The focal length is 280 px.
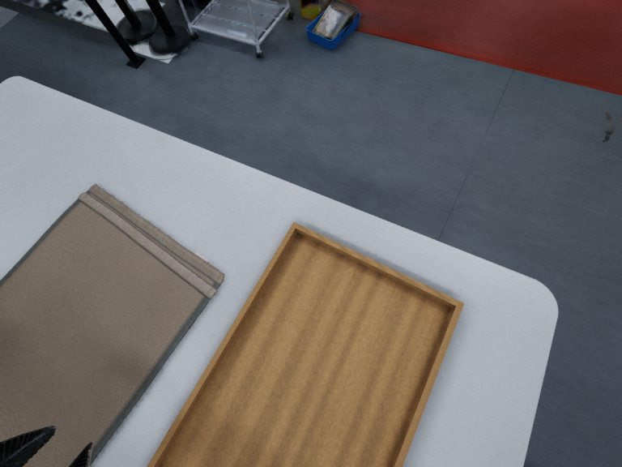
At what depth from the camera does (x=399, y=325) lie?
38.4cm

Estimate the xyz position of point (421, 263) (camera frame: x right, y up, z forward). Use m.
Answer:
(0.163, -0.044, 0.418)

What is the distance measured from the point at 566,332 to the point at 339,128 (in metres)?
1.304

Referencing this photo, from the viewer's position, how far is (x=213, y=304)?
0.430 metres

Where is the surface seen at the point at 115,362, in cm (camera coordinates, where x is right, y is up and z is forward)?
(-28.3, -18.7, 41.1)

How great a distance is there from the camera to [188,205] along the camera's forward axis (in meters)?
0.496

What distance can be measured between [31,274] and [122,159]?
9.78 inches

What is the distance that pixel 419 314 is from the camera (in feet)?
1.265

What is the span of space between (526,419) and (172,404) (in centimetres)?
45.0

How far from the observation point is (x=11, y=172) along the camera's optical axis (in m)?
0.569

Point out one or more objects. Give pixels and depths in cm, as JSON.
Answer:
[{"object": "wooden tray wall", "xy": [262, 281], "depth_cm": 40.8}, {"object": "rack", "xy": [252, 19], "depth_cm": 157.8}, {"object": "bin", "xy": [327, 43], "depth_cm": 169.1}]

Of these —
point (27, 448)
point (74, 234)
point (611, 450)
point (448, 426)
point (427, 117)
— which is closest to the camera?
point (27, 448)

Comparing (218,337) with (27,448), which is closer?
(27,448)

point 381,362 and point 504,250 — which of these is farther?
point 504,250

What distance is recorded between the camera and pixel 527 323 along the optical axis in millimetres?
375

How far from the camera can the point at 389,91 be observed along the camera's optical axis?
156.6 centimetres

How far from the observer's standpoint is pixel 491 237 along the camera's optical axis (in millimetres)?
1213

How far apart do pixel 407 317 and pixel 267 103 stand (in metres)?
1.562
